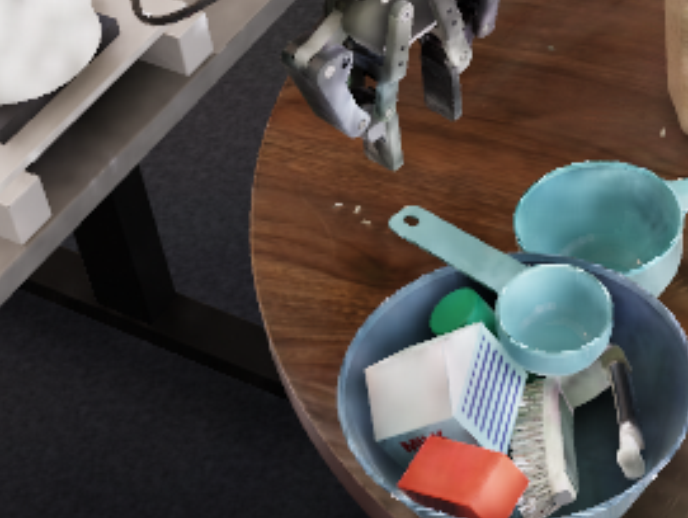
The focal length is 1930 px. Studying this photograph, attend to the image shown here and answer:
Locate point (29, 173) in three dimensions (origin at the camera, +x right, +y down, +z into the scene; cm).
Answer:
(-24.4, -6.6, 151.7)

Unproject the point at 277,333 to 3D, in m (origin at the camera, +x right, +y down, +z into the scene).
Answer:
(-0.037, 0.042, 1.080)

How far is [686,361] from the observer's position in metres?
0.945

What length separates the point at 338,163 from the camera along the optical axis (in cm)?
117.0

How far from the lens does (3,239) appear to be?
1532mm

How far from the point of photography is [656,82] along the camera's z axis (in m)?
1.183

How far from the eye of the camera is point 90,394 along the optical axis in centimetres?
252.8

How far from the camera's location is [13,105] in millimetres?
1539

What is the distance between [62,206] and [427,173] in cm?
48.1

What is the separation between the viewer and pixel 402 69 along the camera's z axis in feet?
3.085

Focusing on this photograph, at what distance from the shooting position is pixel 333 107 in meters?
0.922
